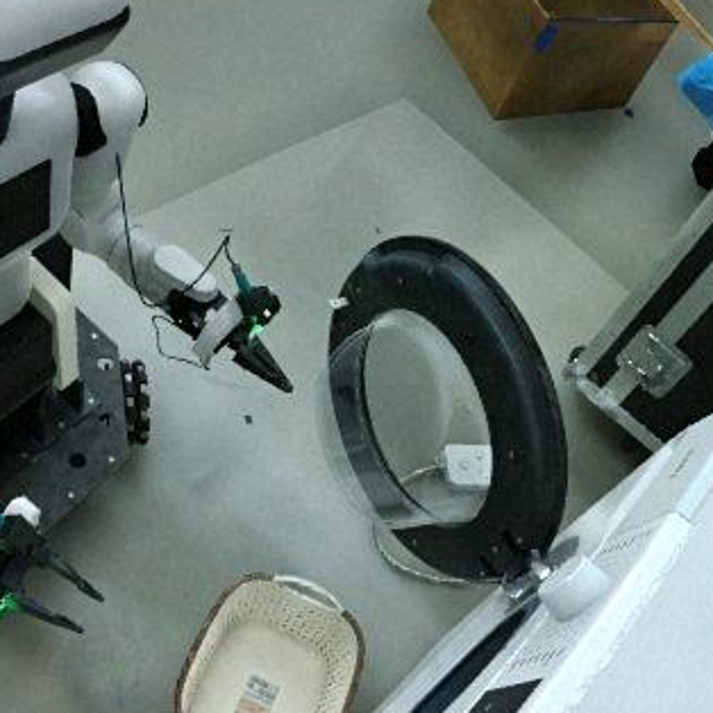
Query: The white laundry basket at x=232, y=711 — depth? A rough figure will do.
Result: 1.3 m
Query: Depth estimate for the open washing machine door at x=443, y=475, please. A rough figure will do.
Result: 1.0 m
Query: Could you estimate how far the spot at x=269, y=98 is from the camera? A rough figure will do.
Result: 2.2 m
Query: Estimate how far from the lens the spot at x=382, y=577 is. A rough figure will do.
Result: 1.5 m
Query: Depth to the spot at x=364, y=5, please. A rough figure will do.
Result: 2.6 m
